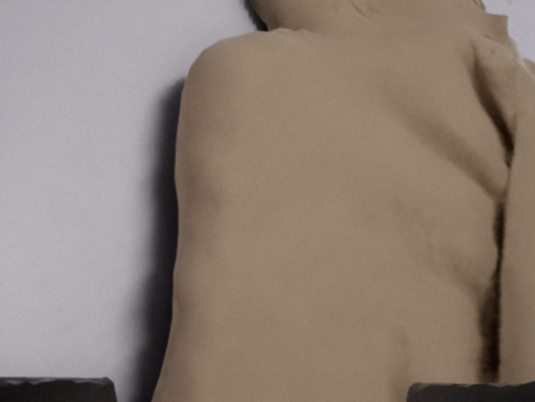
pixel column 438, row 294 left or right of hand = Right
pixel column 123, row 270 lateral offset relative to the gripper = Left by 1.2 in
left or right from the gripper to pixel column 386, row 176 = Right
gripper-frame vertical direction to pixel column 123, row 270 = Down
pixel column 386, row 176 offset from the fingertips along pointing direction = 3.4 in
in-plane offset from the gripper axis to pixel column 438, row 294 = Right by 1.9 in, down by 1.4 in
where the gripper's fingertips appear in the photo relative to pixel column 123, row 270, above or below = Below
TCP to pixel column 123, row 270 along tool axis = 1.9 in
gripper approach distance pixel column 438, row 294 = 2.8 in
